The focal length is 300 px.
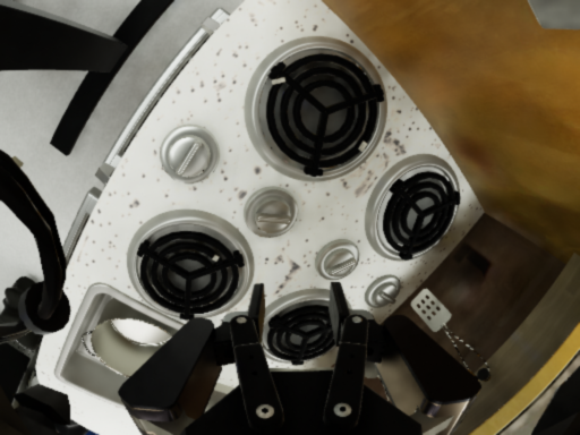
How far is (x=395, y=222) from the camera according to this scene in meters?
0.304

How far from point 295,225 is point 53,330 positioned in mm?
236

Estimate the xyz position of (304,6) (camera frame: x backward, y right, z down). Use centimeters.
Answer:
(-20.8, 1.2, -17.8)

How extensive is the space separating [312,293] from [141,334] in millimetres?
267

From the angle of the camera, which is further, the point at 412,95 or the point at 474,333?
the point at 474,333

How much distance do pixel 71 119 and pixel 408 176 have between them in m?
0.823

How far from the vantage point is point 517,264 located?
0.920 ft

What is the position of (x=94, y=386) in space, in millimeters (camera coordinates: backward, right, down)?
(-353, -315, 273)

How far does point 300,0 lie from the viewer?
20.5 centimetres

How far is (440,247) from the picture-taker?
0.361 meters

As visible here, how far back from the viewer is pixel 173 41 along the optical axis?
2.132 feet

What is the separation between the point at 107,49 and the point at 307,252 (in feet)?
2.012

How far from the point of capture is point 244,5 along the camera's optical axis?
0.198 m

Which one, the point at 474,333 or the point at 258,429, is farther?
the point at 474,333

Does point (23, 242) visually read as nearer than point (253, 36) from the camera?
No

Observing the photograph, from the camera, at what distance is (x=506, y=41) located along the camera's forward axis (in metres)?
0.105

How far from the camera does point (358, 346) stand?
11.2cm
